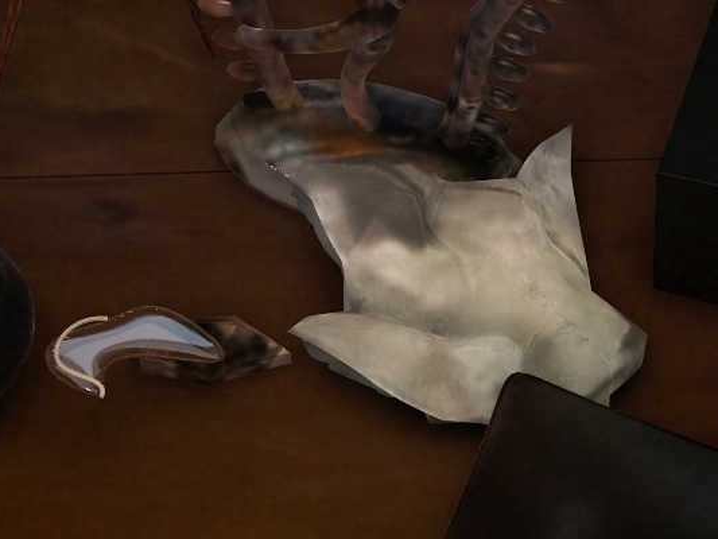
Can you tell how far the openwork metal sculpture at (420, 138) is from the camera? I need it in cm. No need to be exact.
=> ~103 centimetres
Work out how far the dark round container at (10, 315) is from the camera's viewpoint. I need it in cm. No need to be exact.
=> ~97 centimetres
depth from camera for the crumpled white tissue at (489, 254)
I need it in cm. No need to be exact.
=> ~99 centimetres
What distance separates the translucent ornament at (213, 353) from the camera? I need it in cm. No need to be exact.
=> ~99 centimetres
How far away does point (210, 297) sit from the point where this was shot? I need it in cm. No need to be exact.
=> ~103 centimetres
